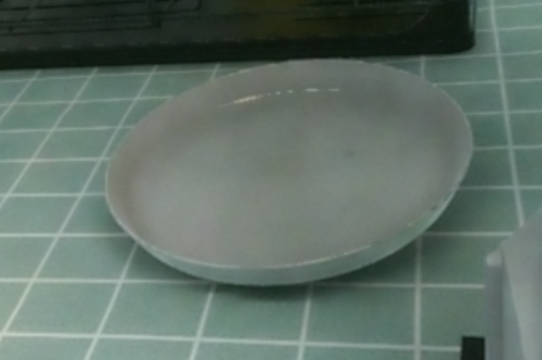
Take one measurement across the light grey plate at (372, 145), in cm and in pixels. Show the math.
Physical size ≈ 18.6 cm
Opposite edges: (105, 198), (473, 146)
Apparent size = √((473 - 105)² + (198 - 146)²) = 372 px
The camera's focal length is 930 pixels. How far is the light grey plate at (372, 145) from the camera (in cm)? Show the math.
Distance from the camera = focal length · physical size / apparent size = 930 · 18.6 / 372 = 46.5 cm
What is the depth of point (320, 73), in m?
0.554
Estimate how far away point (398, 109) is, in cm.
52.1
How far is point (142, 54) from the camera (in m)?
0.700
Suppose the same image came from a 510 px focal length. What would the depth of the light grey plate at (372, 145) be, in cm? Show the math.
Distance from the camera = focal length · physical size / apparent size = 510 · 18.6 / 372 = 25.5 cm
